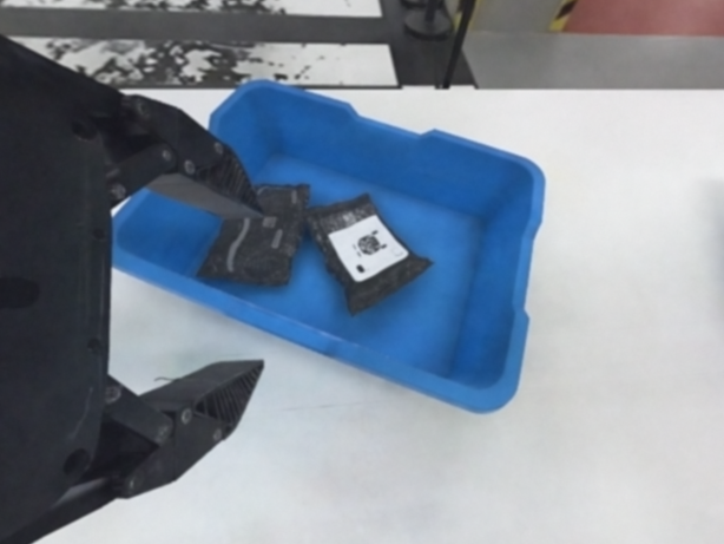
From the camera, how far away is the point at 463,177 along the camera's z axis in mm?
324

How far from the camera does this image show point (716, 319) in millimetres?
316

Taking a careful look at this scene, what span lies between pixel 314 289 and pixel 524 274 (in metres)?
0.186

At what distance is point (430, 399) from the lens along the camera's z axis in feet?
0.878

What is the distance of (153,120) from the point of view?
0.100 m

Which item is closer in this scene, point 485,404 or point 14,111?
point 14,111

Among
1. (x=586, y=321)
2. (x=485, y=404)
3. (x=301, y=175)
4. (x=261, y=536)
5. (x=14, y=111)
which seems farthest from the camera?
(x=301, y=175)

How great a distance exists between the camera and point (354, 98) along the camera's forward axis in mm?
448

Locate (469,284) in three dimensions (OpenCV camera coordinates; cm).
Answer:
(11.0, 1.3, 31.5)

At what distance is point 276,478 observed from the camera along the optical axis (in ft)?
0.778

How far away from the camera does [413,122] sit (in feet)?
1.416

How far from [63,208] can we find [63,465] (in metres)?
0.049

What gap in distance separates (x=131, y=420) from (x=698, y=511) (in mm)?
387

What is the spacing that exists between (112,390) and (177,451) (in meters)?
0.041

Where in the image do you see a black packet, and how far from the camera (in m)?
(351, 260), 0.290 m

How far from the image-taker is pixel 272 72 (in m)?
1.690

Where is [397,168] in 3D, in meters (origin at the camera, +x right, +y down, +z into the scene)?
(0.040, -0.114, 0.343)

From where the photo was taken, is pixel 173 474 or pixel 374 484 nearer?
pixel 173 474
